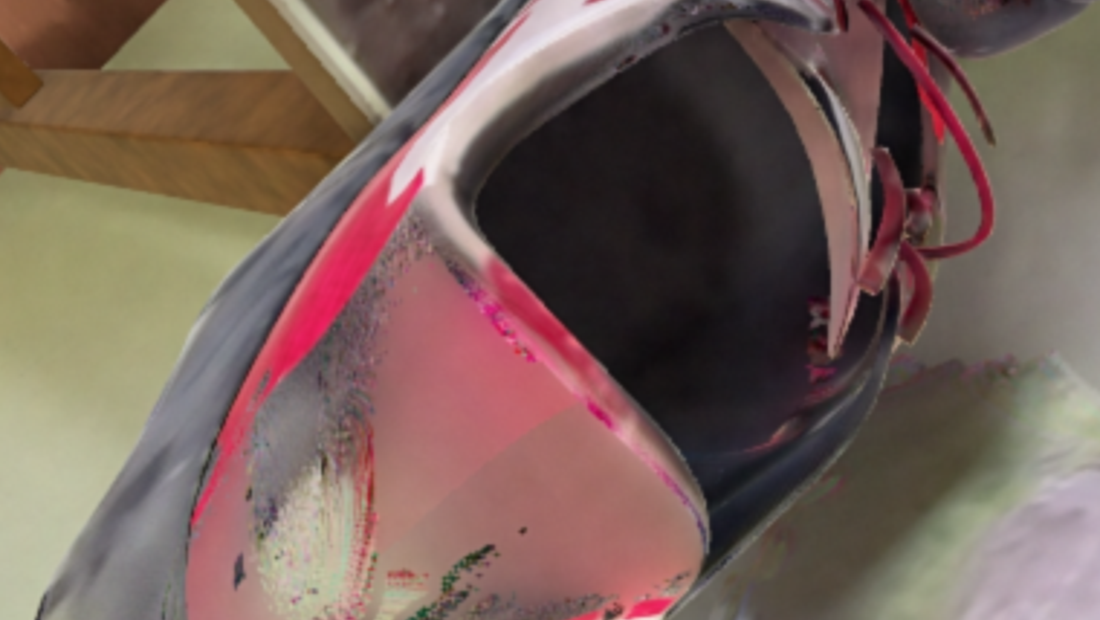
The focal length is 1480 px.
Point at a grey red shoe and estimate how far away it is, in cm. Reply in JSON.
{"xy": [699, 128], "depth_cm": 37.5}
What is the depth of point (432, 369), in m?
0.257
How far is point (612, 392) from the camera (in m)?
0.248
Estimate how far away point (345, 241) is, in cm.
27.6
